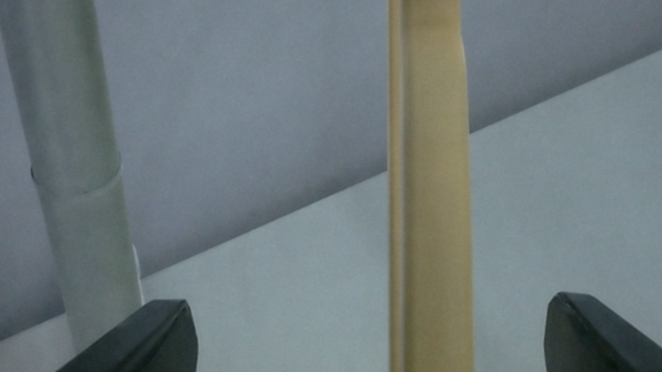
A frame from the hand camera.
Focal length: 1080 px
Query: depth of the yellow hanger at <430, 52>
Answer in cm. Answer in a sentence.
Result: Seen from the camera, the yellow hanger at <430, 52> lies at a depth of 9 cm.
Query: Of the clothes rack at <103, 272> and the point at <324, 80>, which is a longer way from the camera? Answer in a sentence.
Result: For the clothes rack at <103, 272> versus the point at <324, 80>, the deeper object is the point at <324, 80>.
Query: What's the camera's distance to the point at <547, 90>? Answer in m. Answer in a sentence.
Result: In camera coordinates, the point at <547, 90> has a depth of 0.69 m.
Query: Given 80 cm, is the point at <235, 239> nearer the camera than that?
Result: Yes.
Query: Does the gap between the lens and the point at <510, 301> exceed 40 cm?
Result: Yes.
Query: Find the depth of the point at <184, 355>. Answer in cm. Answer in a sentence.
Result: From the lens, the point at <184, 355> is about 14 cm away.
